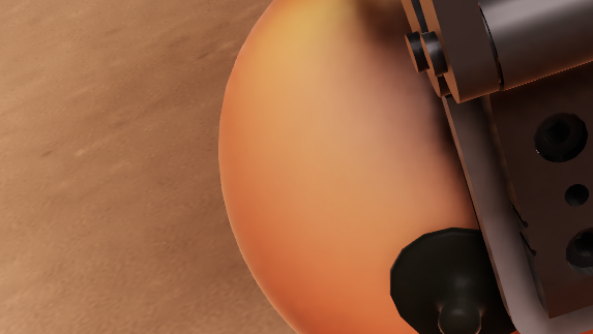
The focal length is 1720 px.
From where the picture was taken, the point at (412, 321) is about 23.5 cm away.
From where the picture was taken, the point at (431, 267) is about 22.9 cm away.
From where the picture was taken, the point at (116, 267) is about 48.4 cm away.
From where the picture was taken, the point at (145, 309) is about 45.9 cm away.
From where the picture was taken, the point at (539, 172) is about 20.9 cm away.
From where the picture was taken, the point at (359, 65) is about 23.4 cm away.
